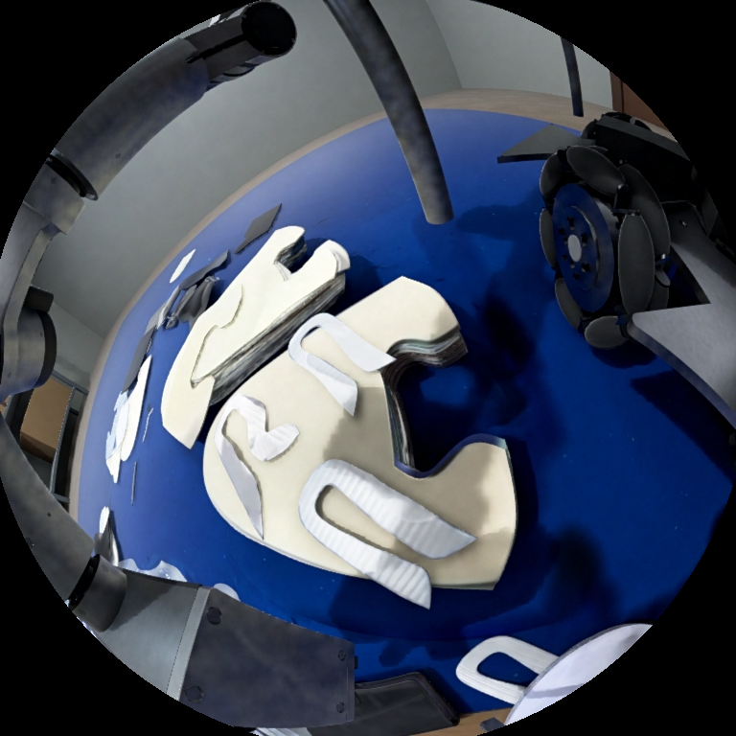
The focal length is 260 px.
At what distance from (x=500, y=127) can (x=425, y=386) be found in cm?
92.4

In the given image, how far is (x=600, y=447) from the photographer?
159 mm

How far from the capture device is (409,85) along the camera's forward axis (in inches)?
3.06

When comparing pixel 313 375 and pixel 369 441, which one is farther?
pixel 313 375

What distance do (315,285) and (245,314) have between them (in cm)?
13.0

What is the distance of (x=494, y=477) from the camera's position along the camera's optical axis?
0.15 metres

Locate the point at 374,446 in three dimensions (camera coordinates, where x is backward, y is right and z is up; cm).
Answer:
(-20.0, 0.5, -6.1)

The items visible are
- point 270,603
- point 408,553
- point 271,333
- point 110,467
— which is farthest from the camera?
point 110,467

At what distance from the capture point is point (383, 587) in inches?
6.97

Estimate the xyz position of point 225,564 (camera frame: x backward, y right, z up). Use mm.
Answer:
(-238, -183, -253)

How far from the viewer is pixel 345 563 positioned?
6.45 inches

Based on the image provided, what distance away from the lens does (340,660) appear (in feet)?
0.19

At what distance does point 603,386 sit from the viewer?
0.18m

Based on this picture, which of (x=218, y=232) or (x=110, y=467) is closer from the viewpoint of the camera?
(x=110, y=467)

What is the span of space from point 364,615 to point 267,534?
12.0 centimetres

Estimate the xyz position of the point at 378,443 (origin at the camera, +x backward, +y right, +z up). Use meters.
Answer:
(-0.200, 0.008, -0.058)

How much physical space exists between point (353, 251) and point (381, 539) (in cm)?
40.9

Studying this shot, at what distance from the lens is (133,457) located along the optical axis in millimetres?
447

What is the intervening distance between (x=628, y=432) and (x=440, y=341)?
0.20 meters

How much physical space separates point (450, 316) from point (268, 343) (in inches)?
9.28

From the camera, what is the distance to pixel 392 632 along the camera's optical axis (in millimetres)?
150

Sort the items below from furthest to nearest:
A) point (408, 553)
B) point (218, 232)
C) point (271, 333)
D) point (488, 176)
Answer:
point (218, 232), point (488, 176), point (271, 333), point (408, 553)

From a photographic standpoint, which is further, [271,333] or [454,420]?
[271,333]
